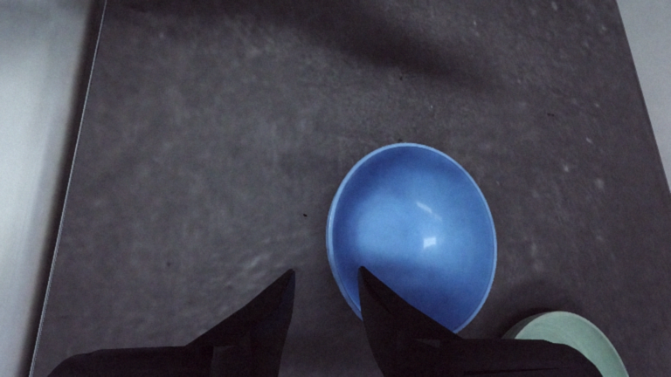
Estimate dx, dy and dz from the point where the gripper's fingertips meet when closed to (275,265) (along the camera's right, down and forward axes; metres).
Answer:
(-0.043, 0.014, 0.062)

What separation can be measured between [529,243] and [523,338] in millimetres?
100

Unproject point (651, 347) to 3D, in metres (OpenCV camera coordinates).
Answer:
(0.405, 0.204, 0.306)

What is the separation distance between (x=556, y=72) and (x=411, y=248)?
367 mm

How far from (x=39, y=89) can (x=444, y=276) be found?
1.050 feet

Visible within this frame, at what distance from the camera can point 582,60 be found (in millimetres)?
382

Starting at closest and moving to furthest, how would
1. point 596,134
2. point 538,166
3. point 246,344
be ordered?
point 246,344
point 538,166
point 596,134

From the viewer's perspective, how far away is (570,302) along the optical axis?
277 millimetres

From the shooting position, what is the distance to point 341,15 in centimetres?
24.9

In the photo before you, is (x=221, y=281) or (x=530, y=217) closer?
(x=221, y=281)

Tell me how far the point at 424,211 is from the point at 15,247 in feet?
0.924

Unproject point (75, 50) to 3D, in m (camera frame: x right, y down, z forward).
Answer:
(-0.183, -0.098, 0.169)

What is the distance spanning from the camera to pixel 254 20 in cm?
21.7

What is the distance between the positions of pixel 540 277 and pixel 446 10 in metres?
0.340

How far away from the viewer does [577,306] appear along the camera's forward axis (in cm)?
27.9

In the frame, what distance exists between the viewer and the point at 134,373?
0.138 ft

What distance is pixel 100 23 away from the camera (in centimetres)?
17.8

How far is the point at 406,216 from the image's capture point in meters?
0.223

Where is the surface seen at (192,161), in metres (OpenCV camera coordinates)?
(-0.108, -0.021, 0.180)

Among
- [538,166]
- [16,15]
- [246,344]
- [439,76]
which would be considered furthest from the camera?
[538,166]

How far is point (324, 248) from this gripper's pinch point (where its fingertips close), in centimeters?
7.7

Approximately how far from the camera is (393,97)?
25.1 centimetres

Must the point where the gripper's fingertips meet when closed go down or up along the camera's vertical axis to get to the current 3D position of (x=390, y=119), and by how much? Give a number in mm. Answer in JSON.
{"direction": "up", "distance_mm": 116}

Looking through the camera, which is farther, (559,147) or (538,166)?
(559,147)

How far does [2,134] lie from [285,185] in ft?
0.569

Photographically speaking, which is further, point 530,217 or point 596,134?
point 596,134

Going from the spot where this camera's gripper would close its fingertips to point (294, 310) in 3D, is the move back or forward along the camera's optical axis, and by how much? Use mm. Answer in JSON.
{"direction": "forward", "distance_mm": 61}
